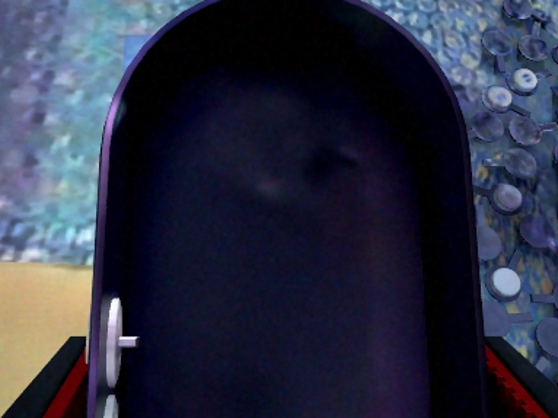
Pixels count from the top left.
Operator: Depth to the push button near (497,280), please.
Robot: It's roughly 24.2 cm from the lens.
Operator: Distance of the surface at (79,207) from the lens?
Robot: 23.1 cm.
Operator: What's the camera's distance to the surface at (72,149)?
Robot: I'd say 24.0 cm.
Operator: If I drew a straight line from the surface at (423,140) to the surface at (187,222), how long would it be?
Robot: Somewhere around 6.1 cm.
